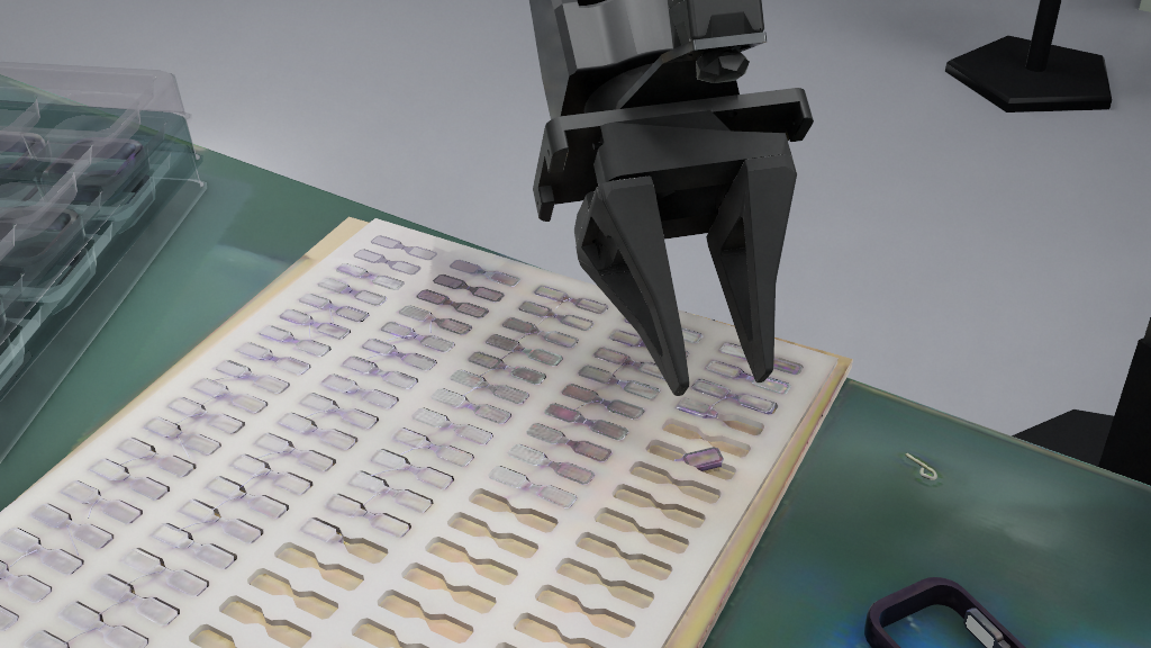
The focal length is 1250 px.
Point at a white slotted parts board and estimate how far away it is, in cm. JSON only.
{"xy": [435, 579], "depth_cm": 44.4}
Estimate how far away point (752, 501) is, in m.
0.47
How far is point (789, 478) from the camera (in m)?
0.49
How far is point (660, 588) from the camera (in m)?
0.44
